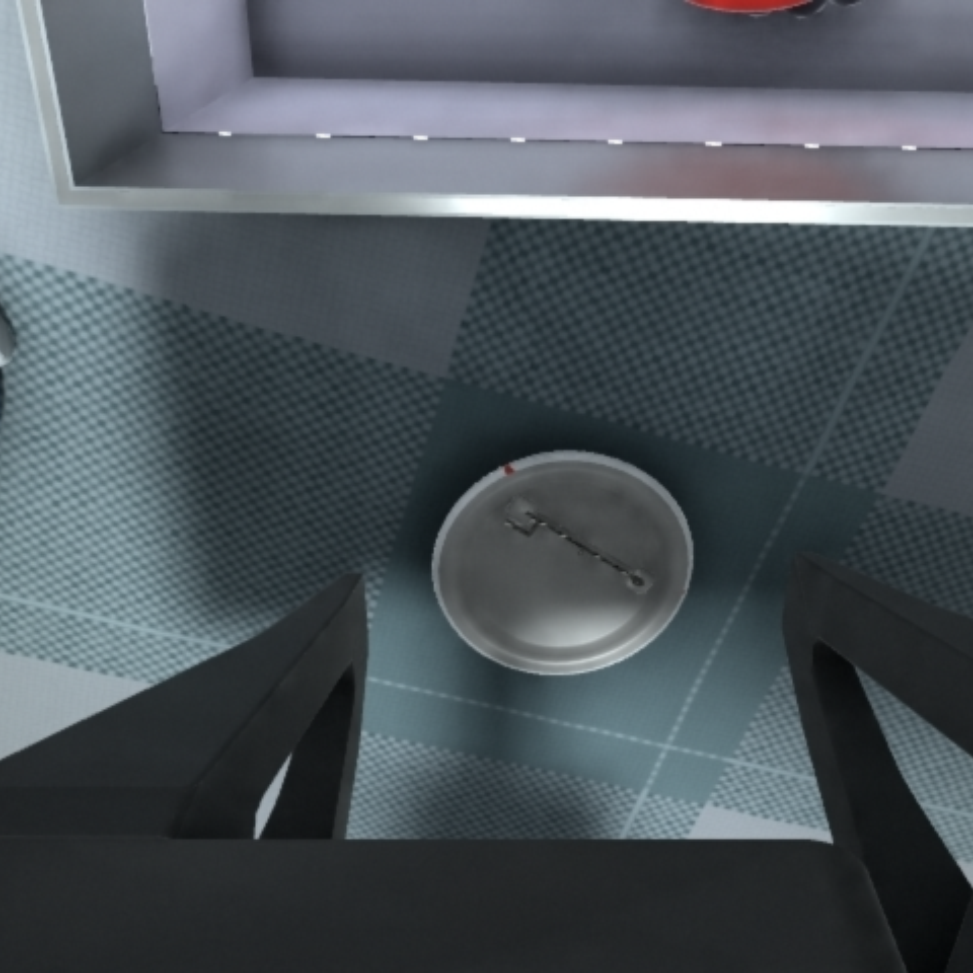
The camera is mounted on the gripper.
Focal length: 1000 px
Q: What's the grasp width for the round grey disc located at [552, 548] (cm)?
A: 4.3cm
